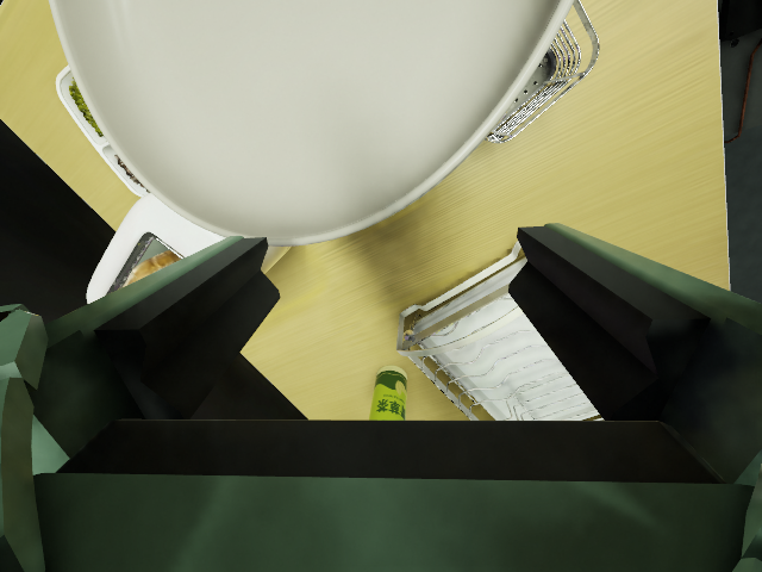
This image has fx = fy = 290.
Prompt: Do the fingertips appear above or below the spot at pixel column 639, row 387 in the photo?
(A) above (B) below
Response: A

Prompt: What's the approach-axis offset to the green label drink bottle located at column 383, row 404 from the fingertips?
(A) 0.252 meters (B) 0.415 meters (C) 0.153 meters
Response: A

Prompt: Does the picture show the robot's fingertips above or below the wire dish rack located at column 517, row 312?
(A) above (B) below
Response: A

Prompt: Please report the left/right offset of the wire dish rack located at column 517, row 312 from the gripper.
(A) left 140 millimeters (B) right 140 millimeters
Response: B

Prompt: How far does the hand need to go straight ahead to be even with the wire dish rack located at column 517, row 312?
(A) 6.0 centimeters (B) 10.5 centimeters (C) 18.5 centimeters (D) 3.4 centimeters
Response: C

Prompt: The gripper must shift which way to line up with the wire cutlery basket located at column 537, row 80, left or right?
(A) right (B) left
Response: A

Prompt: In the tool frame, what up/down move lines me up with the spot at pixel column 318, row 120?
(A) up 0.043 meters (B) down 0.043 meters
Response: A

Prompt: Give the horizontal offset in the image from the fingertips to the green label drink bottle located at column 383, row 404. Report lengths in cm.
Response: Left 1.0 centimeters.

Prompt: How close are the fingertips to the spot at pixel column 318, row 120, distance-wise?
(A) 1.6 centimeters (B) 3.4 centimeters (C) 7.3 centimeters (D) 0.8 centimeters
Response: C

